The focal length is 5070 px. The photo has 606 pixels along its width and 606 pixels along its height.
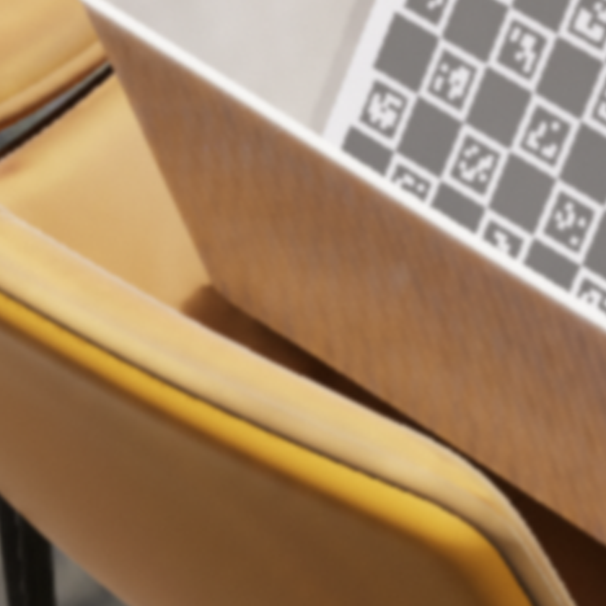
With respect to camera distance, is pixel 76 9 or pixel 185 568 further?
pixel 76 9

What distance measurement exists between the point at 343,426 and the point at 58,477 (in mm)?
181

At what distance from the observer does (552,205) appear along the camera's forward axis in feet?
5.164

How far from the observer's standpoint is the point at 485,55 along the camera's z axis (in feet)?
5.212

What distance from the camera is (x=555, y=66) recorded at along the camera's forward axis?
61.91 inches

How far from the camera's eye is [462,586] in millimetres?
1265

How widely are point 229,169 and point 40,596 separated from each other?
0.307 metres

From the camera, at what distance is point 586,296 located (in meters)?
1.567

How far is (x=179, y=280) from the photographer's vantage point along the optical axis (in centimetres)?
165.8

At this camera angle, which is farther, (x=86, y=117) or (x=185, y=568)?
(x=86, y=117)

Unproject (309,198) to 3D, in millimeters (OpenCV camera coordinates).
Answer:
(2, -31, 1521)

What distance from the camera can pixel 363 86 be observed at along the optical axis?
1618 mm

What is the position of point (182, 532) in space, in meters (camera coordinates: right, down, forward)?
(-0.033, 0.062, 1.380)

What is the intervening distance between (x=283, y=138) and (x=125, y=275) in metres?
0.168

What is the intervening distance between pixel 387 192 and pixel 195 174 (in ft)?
0.438

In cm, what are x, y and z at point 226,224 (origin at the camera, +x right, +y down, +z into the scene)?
(-2.4, -2.5, 159.5)

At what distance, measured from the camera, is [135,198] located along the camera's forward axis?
167.4 cm

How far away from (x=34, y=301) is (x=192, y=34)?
311 millimetres

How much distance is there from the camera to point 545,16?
5.166 feet

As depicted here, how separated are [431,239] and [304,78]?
0.201 meters
